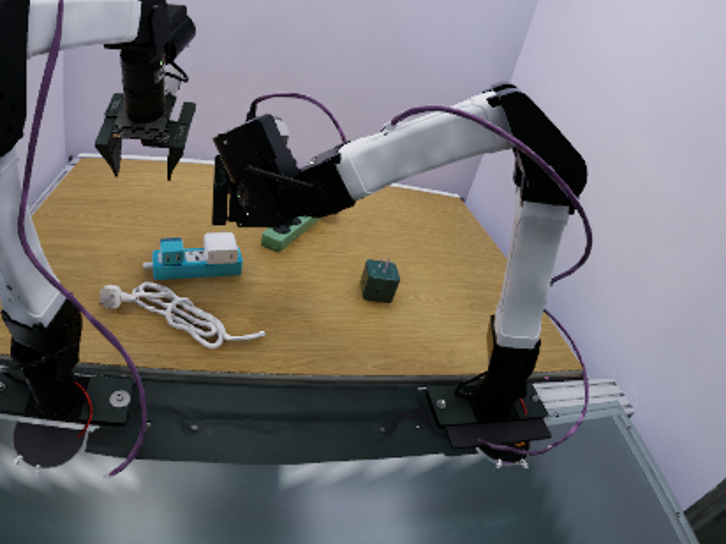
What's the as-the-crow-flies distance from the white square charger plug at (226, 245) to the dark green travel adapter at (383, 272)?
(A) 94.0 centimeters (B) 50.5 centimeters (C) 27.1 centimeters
(C)

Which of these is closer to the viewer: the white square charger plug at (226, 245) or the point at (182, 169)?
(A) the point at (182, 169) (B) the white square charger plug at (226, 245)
(B)

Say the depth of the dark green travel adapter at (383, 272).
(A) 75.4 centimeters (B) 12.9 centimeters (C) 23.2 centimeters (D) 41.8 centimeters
(A)

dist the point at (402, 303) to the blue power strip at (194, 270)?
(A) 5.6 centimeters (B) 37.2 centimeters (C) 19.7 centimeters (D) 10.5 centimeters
(B)

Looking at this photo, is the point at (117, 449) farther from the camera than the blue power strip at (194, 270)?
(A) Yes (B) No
(B)

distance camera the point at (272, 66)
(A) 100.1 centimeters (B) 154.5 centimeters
(A)

